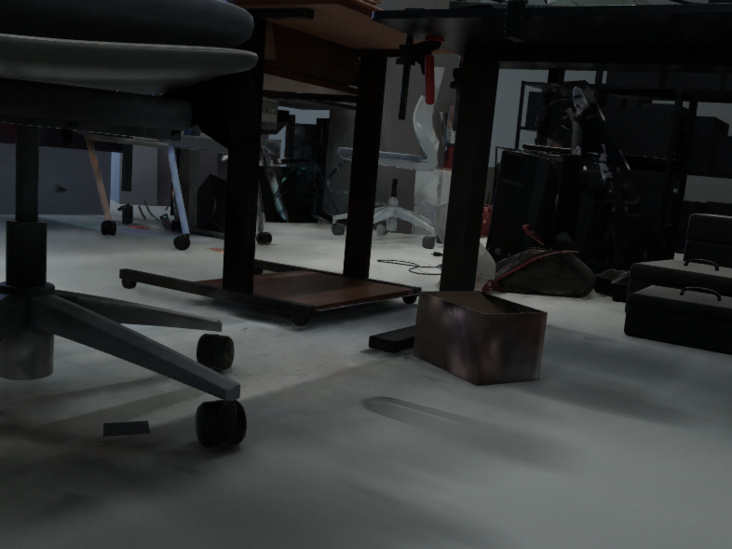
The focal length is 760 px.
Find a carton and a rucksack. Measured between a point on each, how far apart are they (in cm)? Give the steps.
Carton: at (479, 356), depth ≈ 143.9 cm
Rucksack: at (541, 269), depth ≈ 267.3 cm
Offset across the image ≈ 34.4 cm
Depth offset = 267.3 - 143.9 = 123.4 cm
Distance = √(offset across the image² + depth offset²) = √(34.4² + 123.4²) = 128.1 cm
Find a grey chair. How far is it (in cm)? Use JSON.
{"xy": [57, 75], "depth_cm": 80.9}
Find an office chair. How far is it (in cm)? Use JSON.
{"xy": [419, 120], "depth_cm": 372.5}
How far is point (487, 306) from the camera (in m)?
1.63
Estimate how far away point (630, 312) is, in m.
2.07
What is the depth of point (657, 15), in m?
1.30
